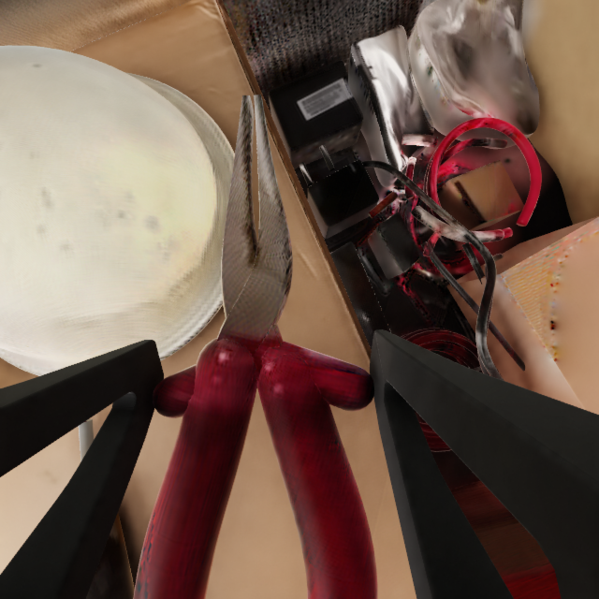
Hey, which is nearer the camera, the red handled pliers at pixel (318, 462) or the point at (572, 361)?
the red handled pliers at pixel (318, 462)
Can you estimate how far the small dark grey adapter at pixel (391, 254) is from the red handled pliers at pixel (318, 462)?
15.5 cm
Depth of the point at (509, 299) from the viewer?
17.7 cm
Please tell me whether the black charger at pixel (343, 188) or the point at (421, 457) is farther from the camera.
the black charger at pixel (343, 188)
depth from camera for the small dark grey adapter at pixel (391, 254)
20.3 cm
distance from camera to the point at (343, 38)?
20.4 cm
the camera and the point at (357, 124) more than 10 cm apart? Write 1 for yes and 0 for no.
1
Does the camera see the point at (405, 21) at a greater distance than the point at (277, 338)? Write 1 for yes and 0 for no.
1
